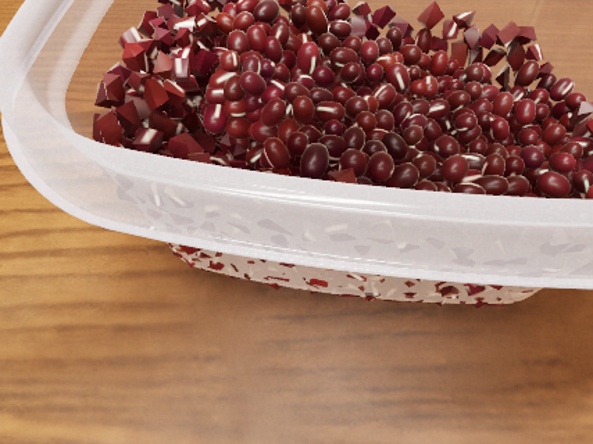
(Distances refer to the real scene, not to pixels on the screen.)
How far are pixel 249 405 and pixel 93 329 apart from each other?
0.170 ft

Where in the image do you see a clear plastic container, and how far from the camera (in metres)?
[150,203], 0.079 metres

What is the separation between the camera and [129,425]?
0.411 ft

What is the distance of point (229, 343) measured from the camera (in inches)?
5.43

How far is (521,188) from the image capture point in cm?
12.1

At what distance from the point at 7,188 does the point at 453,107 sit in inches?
6.07

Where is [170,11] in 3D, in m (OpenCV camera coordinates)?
(-0.037, -0.062, 0.138)

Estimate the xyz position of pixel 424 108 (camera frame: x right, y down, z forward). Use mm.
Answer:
(36, -32, 135)

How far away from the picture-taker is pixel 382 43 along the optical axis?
0.472ft

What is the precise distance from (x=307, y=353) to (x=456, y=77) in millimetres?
98

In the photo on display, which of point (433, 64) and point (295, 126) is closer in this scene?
point (295, 126)

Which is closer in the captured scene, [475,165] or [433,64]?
[475,165]

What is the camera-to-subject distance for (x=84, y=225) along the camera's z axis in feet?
0.53

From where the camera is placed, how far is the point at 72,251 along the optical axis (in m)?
0.15

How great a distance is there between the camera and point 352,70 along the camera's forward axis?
0.13 meters

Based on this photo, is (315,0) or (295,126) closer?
(295,126)

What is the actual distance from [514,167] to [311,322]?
0.232 ft

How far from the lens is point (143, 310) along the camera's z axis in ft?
0.47
